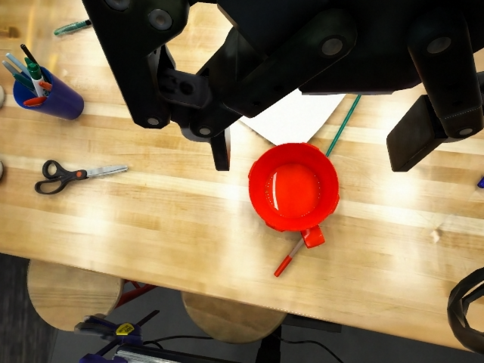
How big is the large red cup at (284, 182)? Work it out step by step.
Actual size ≈ 14.1 cm
Endpoints: (252, 164), (334, 210)
Size in pixels = sqrt((334 - 252)^2 + (210 - 164)^2) = 94 px
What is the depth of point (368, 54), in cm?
8.2
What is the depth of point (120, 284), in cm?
90.1
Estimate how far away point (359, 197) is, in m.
0.511
